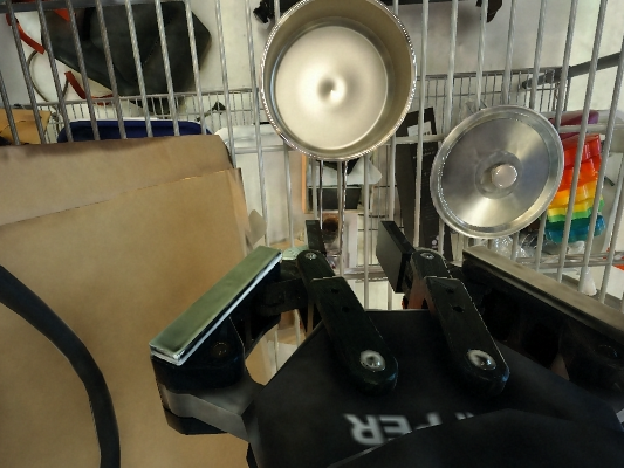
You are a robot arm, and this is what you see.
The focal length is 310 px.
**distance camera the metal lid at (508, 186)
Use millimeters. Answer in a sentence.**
Along the camera's viewing axis, the metal lid at (508, 186) is 246 mm out.

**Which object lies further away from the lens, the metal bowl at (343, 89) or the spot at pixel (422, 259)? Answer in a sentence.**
Of the metal bowl at (343, 89) and the spot at pixel (422, 259), the more distant from the viewpoint is the metal bowl at (343, 89).

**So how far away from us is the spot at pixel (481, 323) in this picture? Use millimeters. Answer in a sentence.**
The depth at the spot at pixel (481, 323) is 87 mm.

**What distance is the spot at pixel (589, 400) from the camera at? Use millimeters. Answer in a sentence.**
In camera coordinates, the spot at pixel (589, 400) has a depth of 76 mm.

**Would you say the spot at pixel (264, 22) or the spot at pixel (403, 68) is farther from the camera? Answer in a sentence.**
In terms of distance to the camera, between the spot at pixel (264, 22) and the spot at pixel (403, 68) the larger belongs to the spot at pixel (264, 22).

